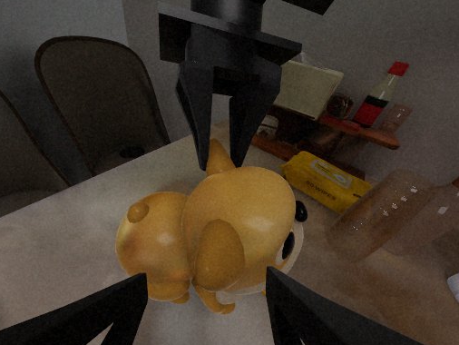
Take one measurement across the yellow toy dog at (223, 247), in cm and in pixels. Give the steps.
Actual size ~ 10.3 cm
Edges: (177, 192), (260, 292)
Size in the image = sqrt((260 - 177)**2 + (292 - 192)**2) = 130 px
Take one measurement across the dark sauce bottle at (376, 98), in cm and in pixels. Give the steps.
Actual size ~ 5.2 cm
Edges: (368, 93), (386, 105)
Size in the image = sqrt((386 - 368)**2 + (105 - 93)**2) = 22 px
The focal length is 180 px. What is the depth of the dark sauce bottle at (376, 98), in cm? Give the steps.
Distance = focal length * actual size / size in the image = 180 * 5.2 / 22 = 42.5 cm
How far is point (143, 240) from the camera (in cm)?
12.6
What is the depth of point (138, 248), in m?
0.125
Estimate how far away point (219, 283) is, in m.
0.082
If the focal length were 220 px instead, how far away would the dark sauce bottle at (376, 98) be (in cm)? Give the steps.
Distance = focal length * actual size / size in the image = 220 * 5.2 / 22 = 52.0 cm
